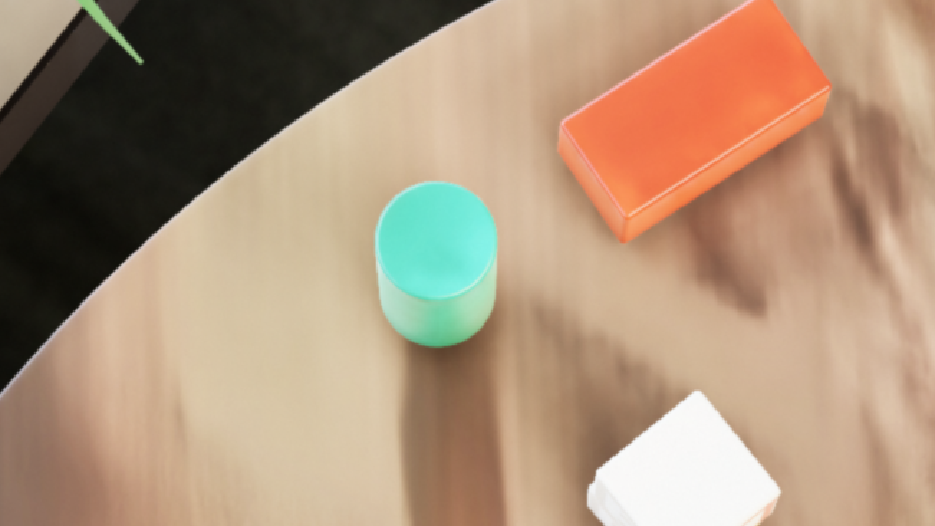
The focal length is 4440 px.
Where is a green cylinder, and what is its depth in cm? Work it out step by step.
Pixel: (422, 233)
Edge pixels: (376, 263), (496, 263)
Size in the image = 496 - 376 = 120 px
Real size ≈ 2.8 cm
Distance = focal length × real size / size in the image = 4440 × 2.8 / 120 = 103.6 cm
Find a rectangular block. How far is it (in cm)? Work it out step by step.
Pixel: (612, 147)
Edge pixels: (583, 188), (804, 45)
Size in the image = √((804 - 583)² + (188 - 45)²) = 263 px
Real size ≈ 6.3 cm
Distance = focal length × real size / size in the image = 4440 × 6.3 / 263 = 106.4 cm
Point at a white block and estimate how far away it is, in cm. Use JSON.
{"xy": [681, 470], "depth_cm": 100.9}
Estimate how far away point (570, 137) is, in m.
1.05
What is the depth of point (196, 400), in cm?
107.7
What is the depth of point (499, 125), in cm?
108.8
